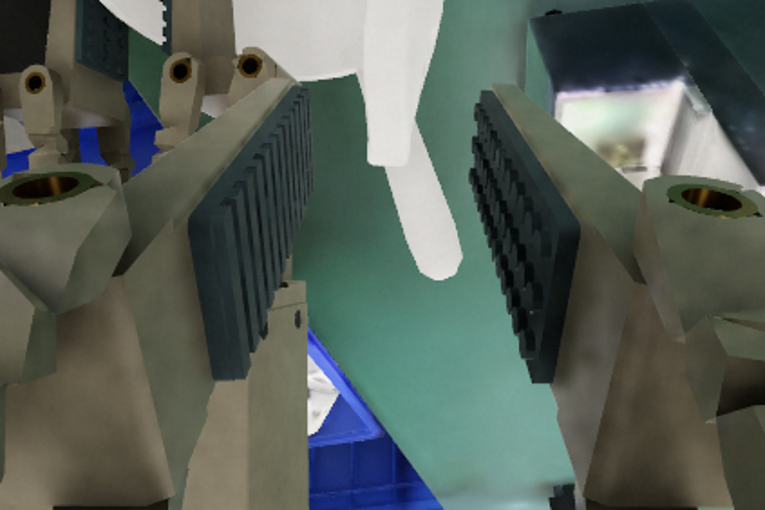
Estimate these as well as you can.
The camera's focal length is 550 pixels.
Can you see if the point at column 688, row 6 is left of the fingertips? Reply YES or NO.
=> NO
After a 9cm push forward along its pointing axis, is the end effector still shy of the point at column 688, row 6? Reply YES or NO.
=> YES
Please report the up or down distance, in the wrist camera image, between the gripper's pointing line and the point at column 688, row 6. (in centimetres) Digits only. Use signs: + is down.
=> -0.6
